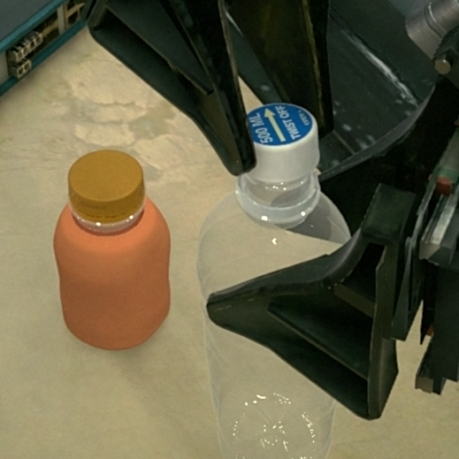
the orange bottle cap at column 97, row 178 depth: 23 inches
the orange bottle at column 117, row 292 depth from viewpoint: 24 inches
